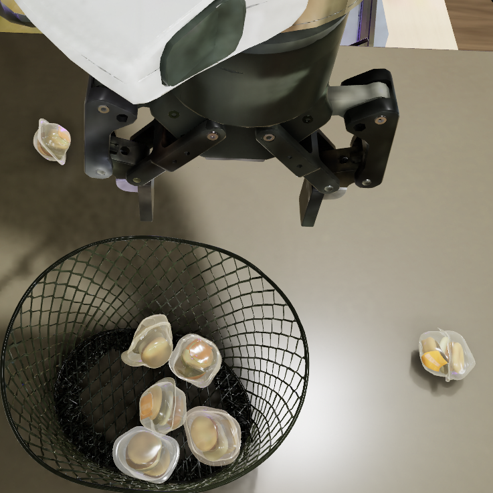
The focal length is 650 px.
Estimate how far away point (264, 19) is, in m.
0.199
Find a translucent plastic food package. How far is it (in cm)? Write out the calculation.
Pixel: (140, 457)
Opposite edges: (114, 443), (176, 465)
Span in pixels = √((176 - 114)² + (465 - 443)²) = 66 px
True span ≈ 4.9 cm
Distance = focal length · true span / span in pixels = 650 · 4.9 / 66 = 48.3 cm
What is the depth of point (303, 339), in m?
0.434
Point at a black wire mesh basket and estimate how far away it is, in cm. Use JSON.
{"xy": [82, 455], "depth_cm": 47.4}
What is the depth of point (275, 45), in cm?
22.4
